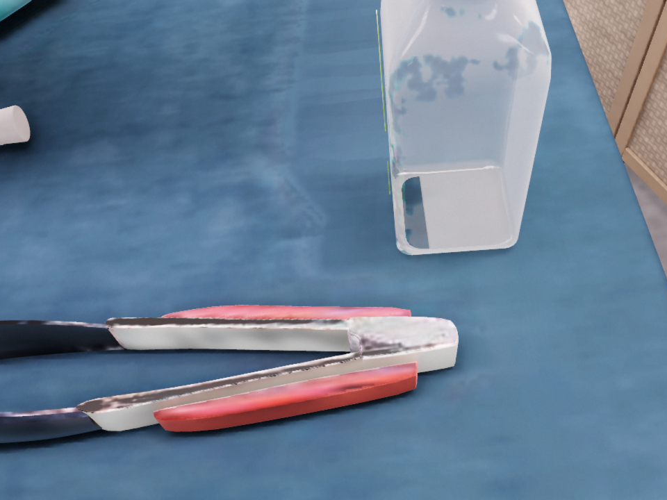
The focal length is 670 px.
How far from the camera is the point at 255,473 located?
10.45 inches

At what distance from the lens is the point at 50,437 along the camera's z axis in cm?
27.9

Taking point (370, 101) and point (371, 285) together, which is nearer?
point (371, 285)

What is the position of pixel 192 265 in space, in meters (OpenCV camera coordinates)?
(-0.067, 0.008, 0.323)

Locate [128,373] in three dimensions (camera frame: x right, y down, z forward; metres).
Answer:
(-0.089, 0.054, 0.295)

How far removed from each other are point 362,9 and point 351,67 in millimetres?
54

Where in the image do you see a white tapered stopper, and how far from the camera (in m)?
(12, 123), 0.364 m

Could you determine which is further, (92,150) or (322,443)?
(92,150)

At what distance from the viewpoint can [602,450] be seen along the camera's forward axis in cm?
25.7

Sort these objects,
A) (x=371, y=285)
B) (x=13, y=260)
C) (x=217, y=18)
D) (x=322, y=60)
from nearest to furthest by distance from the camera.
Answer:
1. (x=371, y=285)
2. (x=13, y=260)
3. (x=322, y=60)
4. (x=217, y=18)

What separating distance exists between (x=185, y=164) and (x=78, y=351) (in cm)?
11.3

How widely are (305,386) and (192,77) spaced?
0.715 ft

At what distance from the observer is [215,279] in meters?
0.318

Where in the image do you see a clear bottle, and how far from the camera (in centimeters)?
[442, 75], 22.2 centimeters

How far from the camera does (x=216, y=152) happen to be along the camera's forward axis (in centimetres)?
36.3

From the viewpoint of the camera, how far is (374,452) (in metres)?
0.265

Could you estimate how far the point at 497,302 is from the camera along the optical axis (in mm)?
297

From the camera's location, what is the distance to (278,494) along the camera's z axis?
260 mm

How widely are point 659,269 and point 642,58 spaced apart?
90.9 cm
